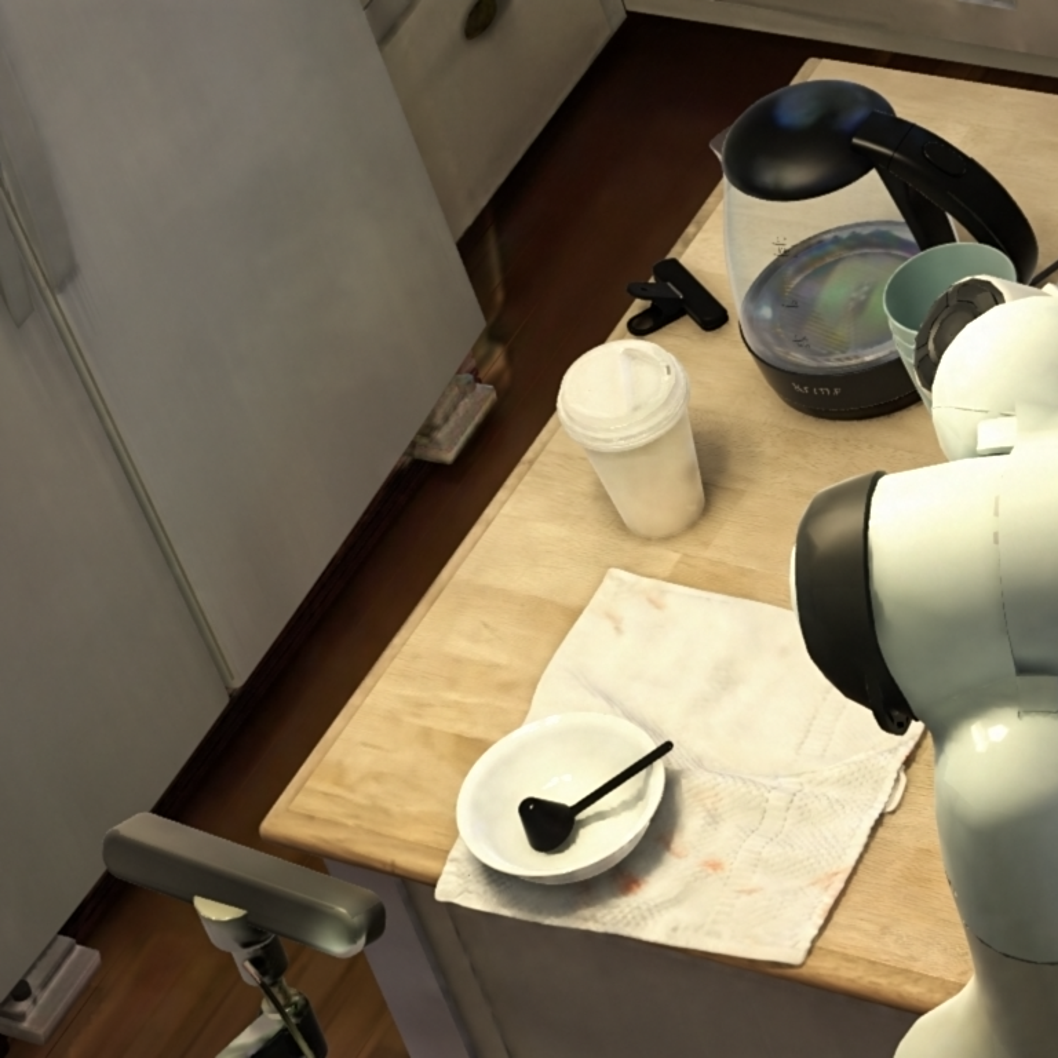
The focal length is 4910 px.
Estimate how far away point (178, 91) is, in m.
4.298
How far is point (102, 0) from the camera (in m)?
4.183
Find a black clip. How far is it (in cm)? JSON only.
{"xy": [690, 299], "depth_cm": 350.9}
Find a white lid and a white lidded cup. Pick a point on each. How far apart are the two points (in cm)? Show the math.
White lid: at (652, 396), depth: about 329.1 cm
White lidded cup: at (653, 496), depth: about 332.4 cm
Difference across the image: about 6.7 cm
Depth difference = 332.4 - 329.1 = 3.3 cm
Distance = sqrt(difference across the image^2 + depth difference^2) = sqrt(6.7^2 + 3.3^2) = 7.5 cm
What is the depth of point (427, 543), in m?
4.764
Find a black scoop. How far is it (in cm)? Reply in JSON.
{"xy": [540, 820], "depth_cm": 314.3}
